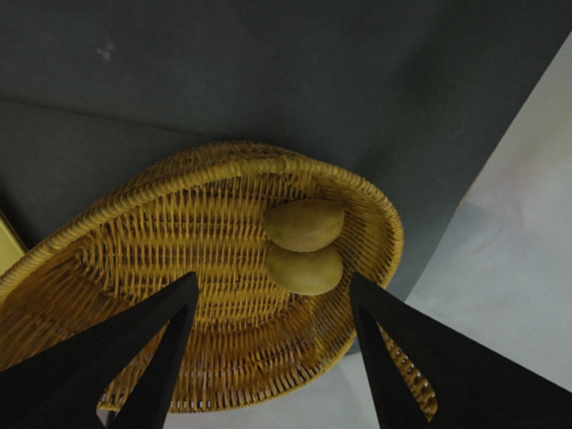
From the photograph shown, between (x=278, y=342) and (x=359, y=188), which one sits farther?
(x=278, y=342)

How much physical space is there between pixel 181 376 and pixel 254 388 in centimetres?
7.2

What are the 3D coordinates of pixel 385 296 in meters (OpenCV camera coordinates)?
(0.036, 0.030, 0.087)

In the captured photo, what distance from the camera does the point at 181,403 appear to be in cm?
21.2

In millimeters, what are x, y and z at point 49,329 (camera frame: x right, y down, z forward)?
(-161, 78, 163)

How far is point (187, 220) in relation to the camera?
0.643 feet

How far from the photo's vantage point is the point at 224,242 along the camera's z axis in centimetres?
21.8

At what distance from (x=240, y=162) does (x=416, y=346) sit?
9.0 centimetres

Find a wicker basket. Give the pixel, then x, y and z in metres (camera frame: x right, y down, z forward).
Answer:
[57, 300], at (-0.166, 0.063, 0.174)

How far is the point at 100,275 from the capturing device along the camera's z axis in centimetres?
20.2

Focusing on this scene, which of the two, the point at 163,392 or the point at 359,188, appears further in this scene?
the point at 359,188

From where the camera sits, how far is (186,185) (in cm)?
10.3

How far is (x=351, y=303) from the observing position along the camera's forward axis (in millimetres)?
114

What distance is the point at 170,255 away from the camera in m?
0.209

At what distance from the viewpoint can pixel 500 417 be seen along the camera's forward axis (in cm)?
4.1

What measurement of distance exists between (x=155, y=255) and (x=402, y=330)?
0.201 metres

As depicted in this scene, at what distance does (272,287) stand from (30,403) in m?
0.225

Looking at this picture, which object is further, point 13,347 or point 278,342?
point 278,342
